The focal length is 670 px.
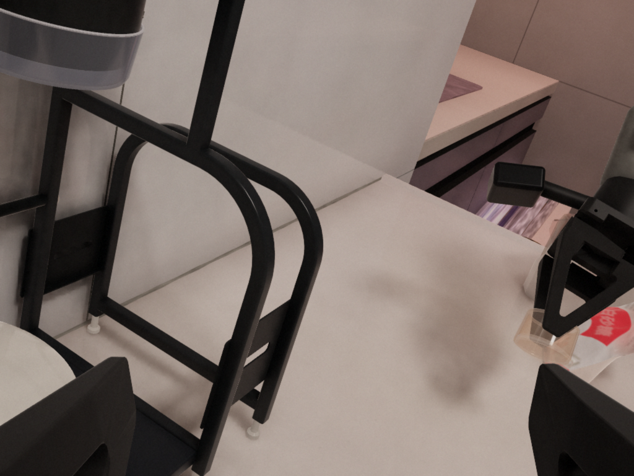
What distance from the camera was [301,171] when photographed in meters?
0.819

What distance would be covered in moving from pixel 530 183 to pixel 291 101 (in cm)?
27.9

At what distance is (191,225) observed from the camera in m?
0.656

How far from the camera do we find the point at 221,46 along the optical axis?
35.2 centimetres

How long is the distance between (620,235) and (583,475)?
469 millimetres

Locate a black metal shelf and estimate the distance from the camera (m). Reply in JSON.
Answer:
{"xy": [46, 276], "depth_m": 0.494}

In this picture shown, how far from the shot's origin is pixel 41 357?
1.120 ft

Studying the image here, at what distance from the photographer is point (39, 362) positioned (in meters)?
0.337

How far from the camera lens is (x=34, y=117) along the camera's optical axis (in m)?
0.430

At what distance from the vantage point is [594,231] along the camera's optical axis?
0.514m

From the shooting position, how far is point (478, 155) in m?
1.992

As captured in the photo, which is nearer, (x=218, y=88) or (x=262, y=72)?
(x=218, y=88)

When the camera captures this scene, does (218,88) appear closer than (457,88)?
Yes

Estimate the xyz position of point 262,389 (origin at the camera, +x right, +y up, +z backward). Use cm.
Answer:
(-4.0, -11.0, -49.0)

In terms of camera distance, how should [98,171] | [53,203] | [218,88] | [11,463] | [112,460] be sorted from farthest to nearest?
[98,171] → [53,203] → [218,88] → [112,460] → [11,463]

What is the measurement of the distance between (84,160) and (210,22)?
0.153 m

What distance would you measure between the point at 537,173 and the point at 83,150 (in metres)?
0.359

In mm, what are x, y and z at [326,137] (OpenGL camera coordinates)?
(12, 125, -840)

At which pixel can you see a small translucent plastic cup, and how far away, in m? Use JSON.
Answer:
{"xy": [536, 345], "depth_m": 0.519}
